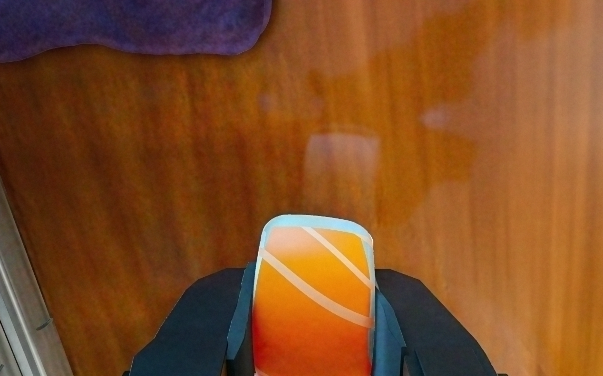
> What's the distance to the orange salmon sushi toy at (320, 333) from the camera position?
The z-distance from the camera to the orange salmon sushi toy at (320, 333) is 11.8 cm.
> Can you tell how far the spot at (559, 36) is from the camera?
The spot at (559, 36) is at a depth of 14.1 cm.
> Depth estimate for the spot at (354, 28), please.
The camera sees the spot at (354, 28) at a depth of 14.8 cm.
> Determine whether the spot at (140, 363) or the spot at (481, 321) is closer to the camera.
For the spot at (140, 363) versus the spot at (481, 321), closer to the camera is the spot at (140, 363).
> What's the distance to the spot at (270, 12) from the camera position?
The distance between the lens and the spot at (270, 12) is 15.0 cm.
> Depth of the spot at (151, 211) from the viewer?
The depth of the spot at (151, 211) is 18.0 cm.
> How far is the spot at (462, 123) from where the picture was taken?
Along the camera's viewing axis, the spot at (462, 123) is 15.3 cm out.
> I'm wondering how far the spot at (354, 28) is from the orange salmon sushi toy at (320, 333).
Between the orange salmon sushi toy at (320, 333) and the spot at (354, 28), the distance is 8.3 cm.
